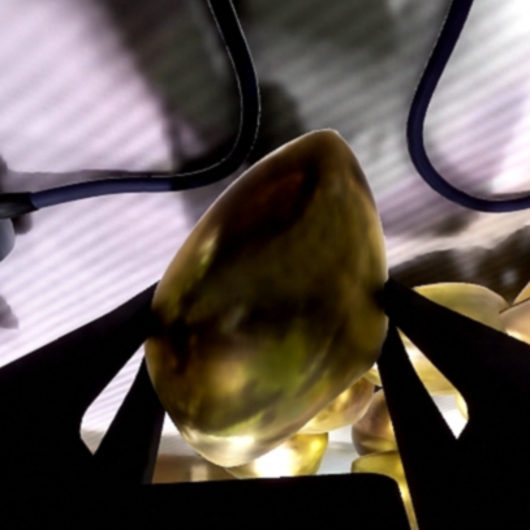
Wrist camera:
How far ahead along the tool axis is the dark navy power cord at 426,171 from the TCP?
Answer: 2.2 cm
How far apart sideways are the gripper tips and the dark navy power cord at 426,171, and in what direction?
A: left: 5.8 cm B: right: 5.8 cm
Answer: B: right: 5.8 cm
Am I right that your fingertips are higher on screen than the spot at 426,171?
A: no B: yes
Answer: A: no
